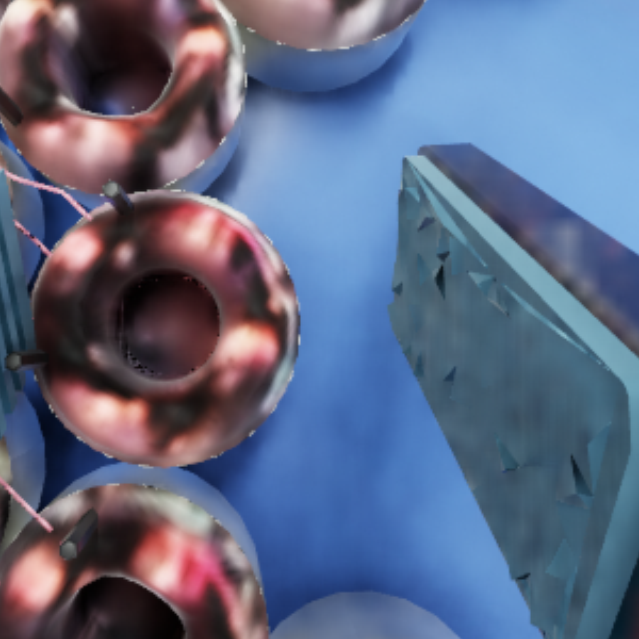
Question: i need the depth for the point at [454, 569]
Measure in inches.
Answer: 4.2 in

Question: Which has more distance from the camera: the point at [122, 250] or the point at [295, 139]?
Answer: the point at [295, 139]

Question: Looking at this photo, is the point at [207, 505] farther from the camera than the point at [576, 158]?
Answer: no

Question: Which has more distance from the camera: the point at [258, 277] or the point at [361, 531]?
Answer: the point at [361, 531]

